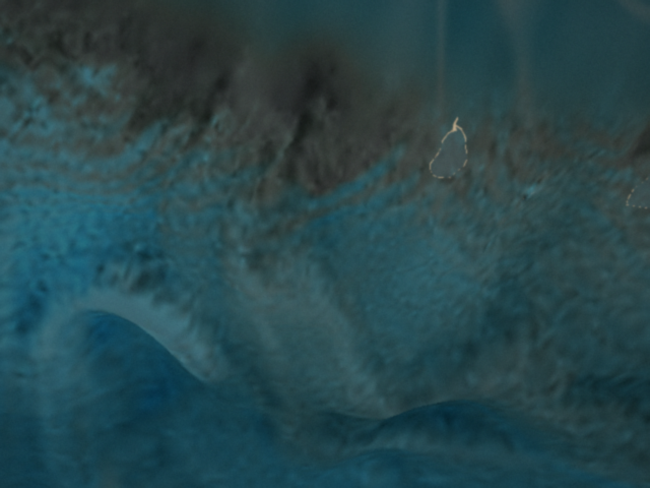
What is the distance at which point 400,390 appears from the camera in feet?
0.262

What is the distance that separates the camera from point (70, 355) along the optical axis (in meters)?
0.080

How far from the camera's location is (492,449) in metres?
0.062

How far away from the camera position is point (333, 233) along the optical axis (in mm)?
104

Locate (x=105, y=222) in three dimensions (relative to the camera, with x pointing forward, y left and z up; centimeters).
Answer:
(9.2, 3.1, 0.3)

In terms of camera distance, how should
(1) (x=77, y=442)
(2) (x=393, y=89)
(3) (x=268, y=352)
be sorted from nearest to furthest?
(1) (x=77, y=442)
(3) (x=268, y=352)
(2) (x=393, y=89)

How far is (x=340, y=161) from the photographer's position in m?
0.110

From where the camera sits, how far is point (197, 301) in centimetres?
9.2

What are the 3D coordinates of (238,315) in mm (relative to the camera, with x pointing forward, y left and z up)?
(93, 13, -10)

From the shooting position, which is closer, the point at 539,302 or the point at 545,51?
the point at 539,302

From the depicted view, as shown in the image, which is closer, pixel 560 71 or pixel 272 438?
pixel 272 438

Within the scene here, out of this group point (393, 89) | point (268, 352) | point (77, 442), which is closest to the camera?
point (77, 442)

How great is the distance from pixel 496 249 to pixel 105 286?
54 mm

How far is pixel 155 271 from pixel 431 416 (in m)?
0.045

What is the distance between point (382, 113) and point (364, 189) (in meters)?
0.014

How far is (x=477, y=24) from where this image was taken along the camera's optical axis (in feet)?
0.366

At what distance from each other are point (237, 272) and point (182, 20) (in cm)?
4.3

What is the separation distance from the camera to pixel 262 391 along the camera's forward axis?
0.081m

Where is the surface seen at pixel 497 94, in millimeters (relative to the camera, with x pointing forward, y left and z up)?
(111, -30, 26)

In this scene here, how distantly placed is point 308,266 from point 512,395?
0.040 meters

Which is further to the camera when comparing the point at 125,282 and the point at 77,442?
the point at 125,282

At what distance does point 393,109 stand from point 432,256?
0.028m

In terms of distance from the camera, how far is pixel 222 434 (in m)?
0.071
